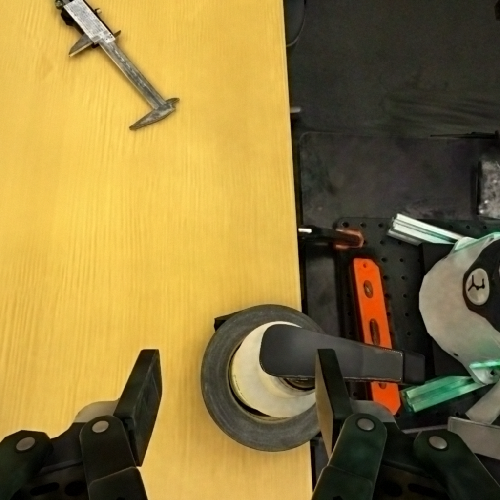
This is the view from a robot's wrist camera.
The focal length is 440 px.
> how much sideways and how much vertical for the gripper to target the spot at x=49, y=407
Tell me briefly.
Translate 18.5 cm to the left and 18.3 cm down.
> The orange spirit level @ x=369, y=332 within 25 cm of the fingers' ends?
no
> How much further along its pointing direction must the tool tip go to reach the level of the spot at x=49, y=407? Tell me briefly.
18.6 cm forward.
> What forward advance puts the fingertips level with the spot at x=461, y=350? Tell me briefly.
Approximately 29.4 cm.
> how far ahead of the gripper tips is the spot at x=239, y=262 along its axis
Tell me briefly.
It's 29.0 cm.
